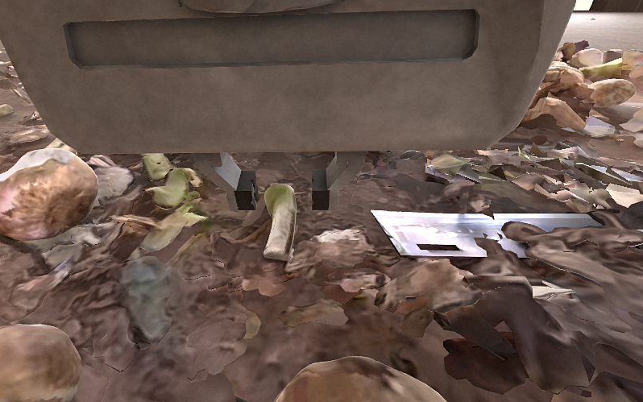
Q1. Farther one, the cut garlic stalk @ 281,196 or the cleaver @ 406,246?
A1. The cut garlic stalk.

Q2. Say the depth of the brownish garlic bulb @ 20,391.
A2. About 0.084 meters.

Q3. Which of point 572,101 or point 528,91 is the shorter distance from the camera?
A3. Point 528,91.

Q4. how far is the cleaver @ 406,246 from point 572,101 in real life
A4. About 0.358 meters.

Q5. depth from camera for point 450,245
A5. About 0.163 meters.

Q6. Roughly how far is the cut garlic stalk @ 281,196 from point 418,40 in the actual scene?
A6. About 0.113 meters.

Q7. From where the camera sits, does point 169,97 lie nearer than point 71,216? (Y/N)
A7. Y.

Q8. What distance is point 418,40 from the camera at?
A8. About 0.111 meters.

